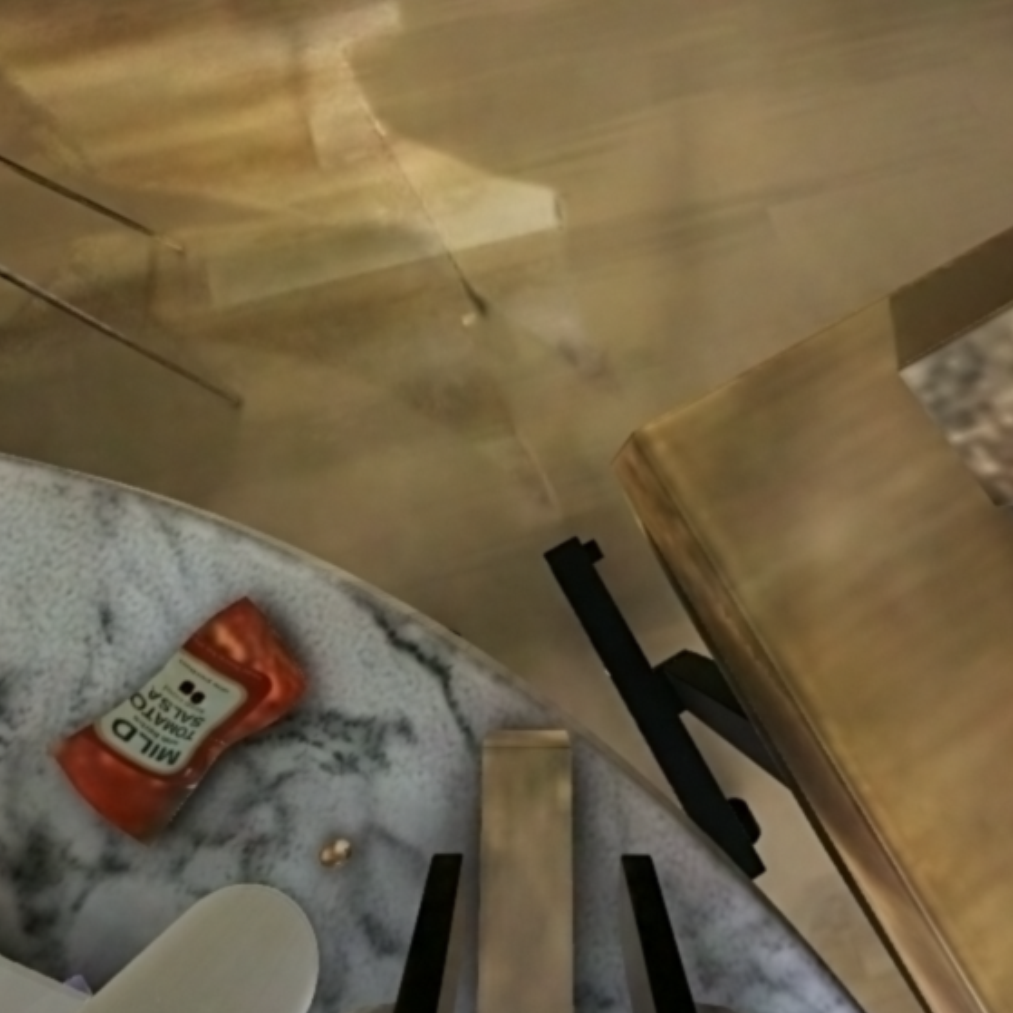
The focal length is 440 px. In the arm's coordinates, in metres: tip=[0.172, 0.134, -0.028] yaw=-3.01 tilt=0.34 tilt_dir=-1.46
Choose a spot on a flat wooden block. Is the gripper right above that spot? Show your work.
Flat wooden block: pixel (528, 832)
Spot straight below the gripper: (538, 843)
Gap right in the image ≈ -0.004 m
Gap up in the image ≈ 0.003 m
Image right, in the arm's axes = (cos(yaw), sin(yaw)) = (cos(-3.01), sin(-3.01)) = (-0.991, -0.131)
Image up, in the arm's axes = (-sin(yaw), cos(yaw)) = (0.131, -0.991)
Move = gap right × image right + gap up × image up = -0.004 × (-0.991, -0.131) + 0.003 × (0.131, -0.991) = (0.004, -0.002) m
Target = tip + move = (0.172, 0.134) + (0.004, -0.002) = (0.176, 0.132) m
Length of the move = √(0.004² + (-0.002)²) = 0.004 m
Lined up (within 0.02 m)? 0.004 < 0.02, so yes
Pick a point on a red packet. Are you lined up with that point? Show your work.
Red packet: pixel (162, 723)
Spot straight below the gripper: (538, 843)
Gap right in the image ≈ -0.111 m
Gap up in the image ≈ 0.029 m
Image right, in the arm's axes = (cos(yaw), sin(yaw)) = (cos(-3.01), sin(-3.01)) = (-0.991, -0.131)
Image up, in the arm's axes = (-sin(yaw), cos(yaw)) = (0.131, -0.991)
Move = gap right × image right + gap up × image up = -0.111 × (-0.991, -0.131) + 0.029 × (0.131, -0.991) = (0.114, -0.014) m
Target = tip + move = (0.172, 0.134) + (0.114, -0.014) = (0.286, 0.120) m
Length of the move = √(0.114² + (-0.014)²) = 0.115 m
Lined up (within 0.02 m)? 0.115 ≥ 0.02, so no
